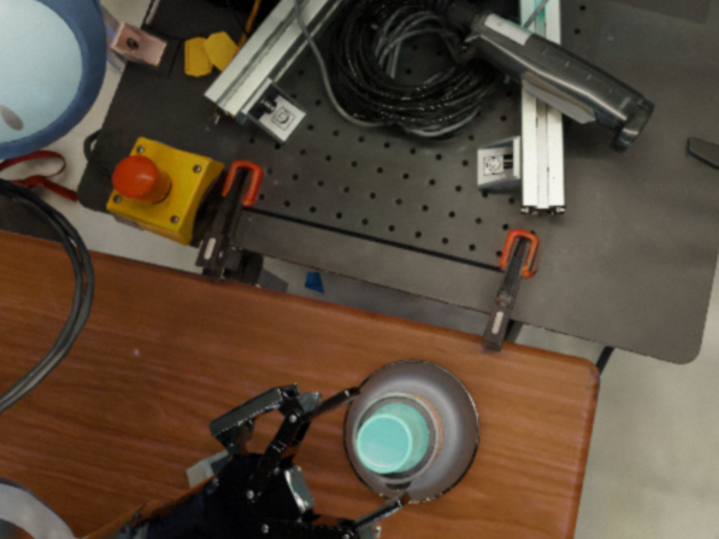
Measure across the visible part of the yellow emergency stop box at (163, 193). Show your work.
Physical size ≈ 7.8 cm
Edges: (150, 232), (178, 149)
Size in pixels = √((178 − 150)² + (232 − 149)²) = 88 px
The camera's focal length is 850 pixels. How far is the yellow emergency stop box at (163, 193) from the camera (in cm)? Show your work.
Distance = focal length × physical size / size in pixels = 850 × 7.8 / 88 = 75.3 cm
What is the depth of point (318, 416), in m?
0.598
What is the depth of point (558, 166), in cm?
75.6
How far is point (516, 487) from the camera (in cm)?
72.8
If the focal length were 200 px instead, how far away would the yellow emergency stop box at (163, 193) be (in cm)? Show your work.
Distance = focal length × physical size / size in pixels = 200 × 7.8 / 88 = 17.7 cm
